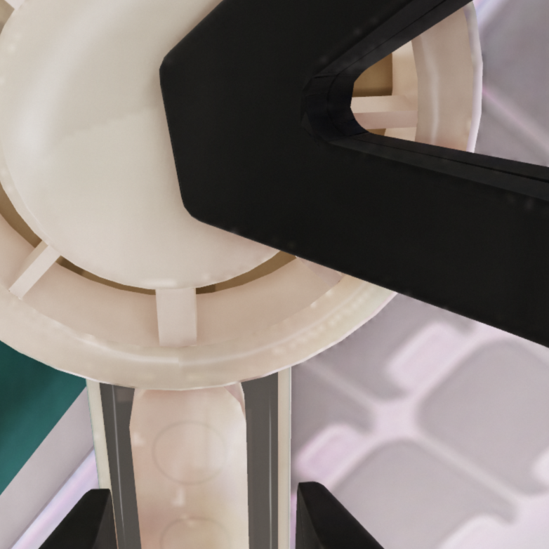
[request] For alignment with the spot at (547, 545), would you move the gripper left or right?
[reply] right
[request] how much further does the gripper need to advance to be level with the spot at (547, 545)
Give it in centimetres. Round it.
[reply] 4 centimetres
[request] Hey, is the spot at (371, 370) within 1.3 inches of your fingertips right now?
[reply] no
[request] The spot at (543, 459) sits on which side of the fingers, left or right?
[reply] right
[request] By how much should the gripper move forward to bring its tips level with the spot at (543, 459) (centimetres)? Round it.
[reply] 4 centimetres
